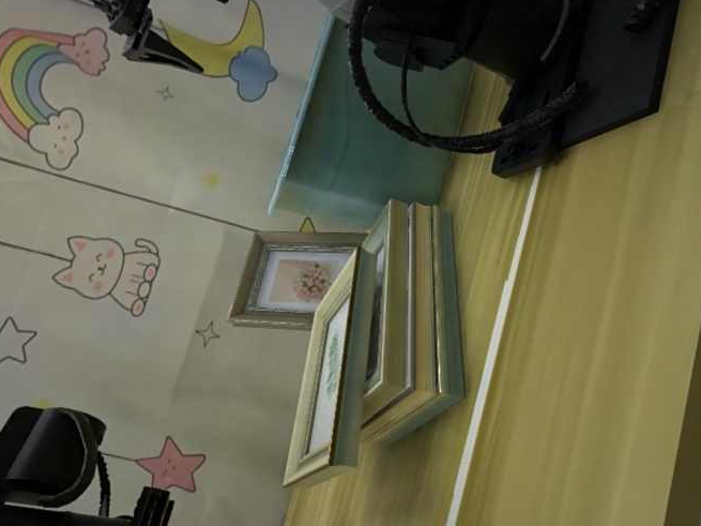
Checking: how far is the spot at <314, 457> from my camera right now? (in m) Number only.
0.379

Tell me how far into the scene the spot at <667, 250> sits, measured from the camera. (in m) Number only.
0.195

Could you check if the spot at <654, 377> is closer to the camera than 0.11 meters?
no

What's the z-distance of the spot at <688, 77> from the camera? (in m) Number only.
0.209

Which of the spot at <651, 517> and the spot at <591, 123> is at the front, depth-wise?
spot at <651, 517>

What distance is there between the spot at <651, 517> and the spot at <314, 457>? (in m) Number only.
0.264

